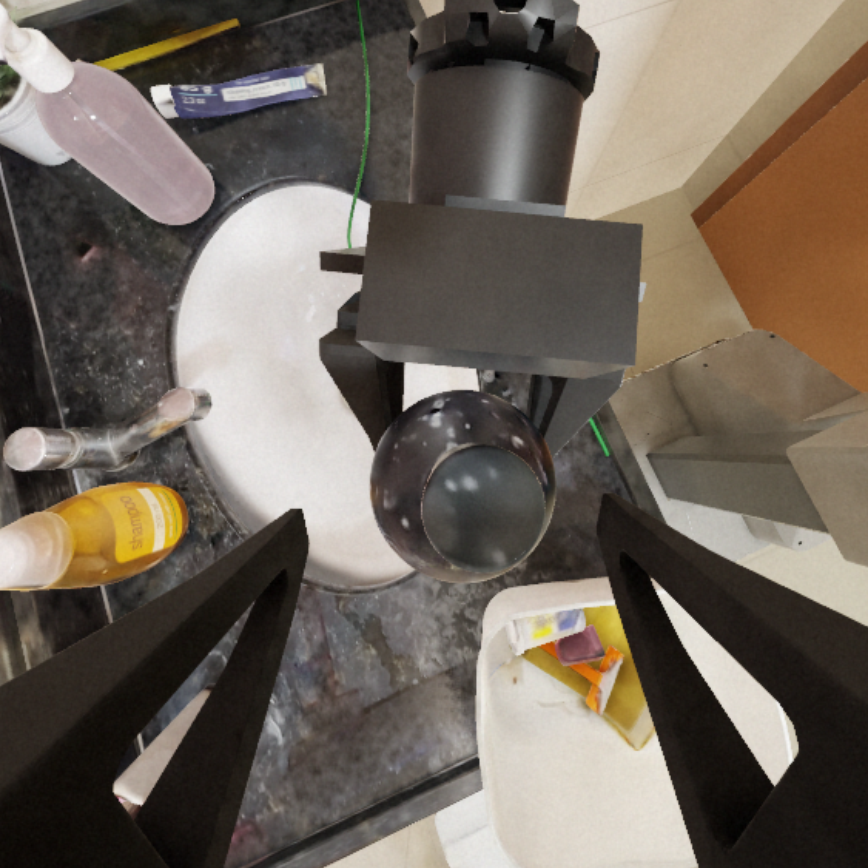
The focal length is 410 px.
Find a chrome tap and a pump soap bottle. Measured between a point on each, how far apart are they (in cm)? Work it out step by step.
Chrome tap: at (190, 406), depth ≈ 30.8 cm
Pump soap bottle: at (110, 105), depth ≈ 29.8 cm
Gap across the image ≈ 22.8 cm
Depth gap = 30.8 - 29.8 = 1.0 cm
Straight-line distance = √(gap across the image² + depth gap²) = √(22.8² + 1.0²) = 22.8 cm
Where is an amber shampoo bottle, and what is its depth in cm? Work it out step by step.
Position in the image: (104, 551)
Edge pixels: (109, 485), (117, 581)
Size in the image = √((117 - 109)² + (581 - 485)²) = 96 px
Real size ≈ 6.8 cm
Distance = focal length · real size / size in the image = 410 · 6.8 / 96 = 29.0 cm
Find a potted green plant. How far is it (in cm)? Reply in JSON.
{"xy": [8, 107], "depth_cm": 35.9}
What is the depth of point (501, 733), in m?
0.304
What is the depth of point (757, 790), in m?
0.072
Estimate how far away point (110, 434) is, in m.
0.335
